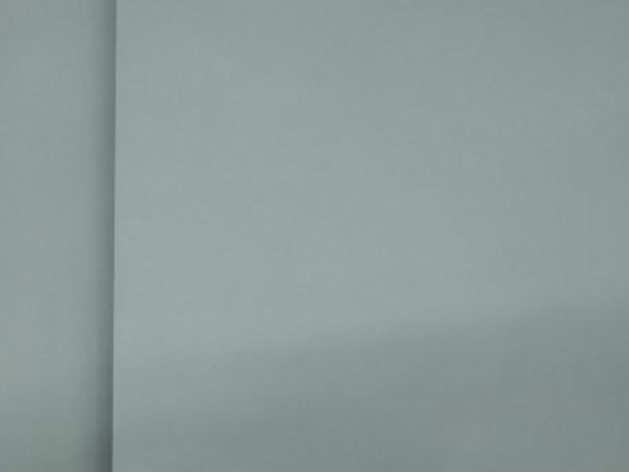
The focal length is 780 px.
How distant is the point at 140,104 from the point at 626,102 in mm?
78

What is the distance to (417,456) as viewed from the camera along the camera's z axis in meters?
0.105

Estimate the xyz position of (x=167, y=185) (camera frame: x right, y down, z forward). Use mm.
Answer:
(-22, -8, 118)

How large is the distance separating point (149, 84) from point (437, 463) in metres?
0.072

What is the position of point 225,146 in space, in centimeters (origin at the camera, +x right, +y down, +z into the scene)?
(-1.4, -1.4, 12.2)

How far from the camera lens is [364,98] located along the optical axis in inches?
5.03

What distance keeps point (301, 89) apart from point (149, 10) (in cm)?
2.9

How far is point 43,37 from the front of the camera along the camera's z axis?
0.134m

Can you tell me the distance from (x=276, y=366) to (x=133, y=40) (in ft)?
0.193

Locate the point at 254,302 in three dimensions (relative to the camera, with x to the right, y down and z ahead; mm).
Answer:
(-9, 10, 112)

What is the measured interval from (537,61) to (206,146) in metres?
0.056

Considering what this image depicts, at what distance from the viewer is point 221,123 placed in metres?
0.124

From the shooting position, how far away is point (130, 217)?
115 mm

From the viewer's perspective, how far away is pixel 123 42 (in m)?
0.128

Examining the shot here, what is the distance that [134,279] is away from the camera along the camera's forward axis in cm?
11.1

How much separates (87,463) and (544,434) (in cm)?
6.3

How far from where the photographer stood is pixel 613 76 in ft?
0.430

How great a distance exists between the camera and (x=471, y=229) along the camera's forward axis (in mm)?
119

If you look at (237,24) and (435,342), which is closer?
(435,342)
